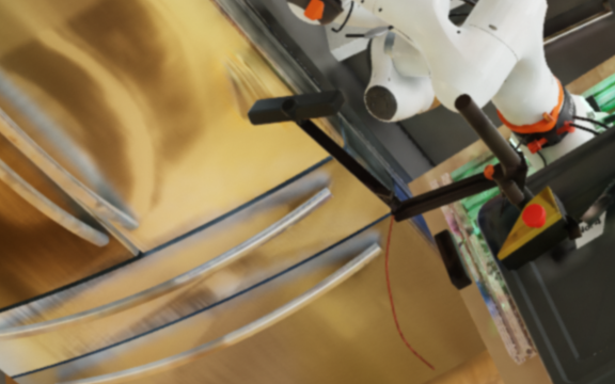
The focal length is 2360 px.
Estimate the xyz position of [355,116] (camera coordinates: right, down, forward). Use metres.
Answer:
(0.092, -0.145, 4.551)

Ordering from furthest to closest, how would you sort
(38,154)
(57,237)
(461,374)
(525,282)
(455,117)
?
(461,374) → (455,117) → (57,237) → (38,154) → (525,282)

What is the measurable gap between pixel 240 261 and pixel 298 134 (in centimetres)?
36.6

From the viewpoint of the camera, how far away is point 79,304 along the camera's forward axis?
15.369 ft

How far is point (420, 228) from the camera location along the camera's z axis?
4.740m

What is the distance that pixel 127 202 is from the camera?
4.438 meters

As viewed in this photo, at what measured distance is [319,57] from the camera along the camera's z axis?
448.2cm

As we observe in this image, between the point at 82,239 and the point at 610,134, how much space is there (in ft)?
3.641

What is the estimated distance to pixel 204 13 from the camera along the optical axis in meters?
4.102

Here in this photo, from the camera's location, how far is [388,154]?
4.661m

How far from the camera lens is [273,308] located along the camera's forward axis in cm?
479.9

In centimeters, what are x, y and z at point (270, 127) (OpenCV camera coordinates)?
(-6.8, -12.0, 437.0)

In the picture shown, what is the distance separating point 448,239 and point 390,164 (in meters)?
0.553

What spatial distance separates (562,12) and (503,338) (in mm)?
852

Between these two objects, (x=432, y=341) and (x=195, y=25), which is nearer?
(x=195, y=25)

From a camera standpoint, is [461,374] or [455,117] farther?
[461,374]

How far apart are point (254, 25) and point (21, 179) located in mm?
503

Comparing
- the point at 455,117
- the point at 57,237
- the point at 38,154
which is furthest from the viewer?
the point at 455,117

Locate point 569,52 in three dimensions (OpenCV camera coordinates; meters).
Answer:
(0.526, -0.280, 4.729)

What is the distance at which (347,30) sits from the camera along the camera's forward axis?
4574 mm

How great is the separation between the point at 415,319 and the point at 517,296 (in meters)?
1.086

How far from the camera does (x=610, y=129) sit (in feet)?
12.946
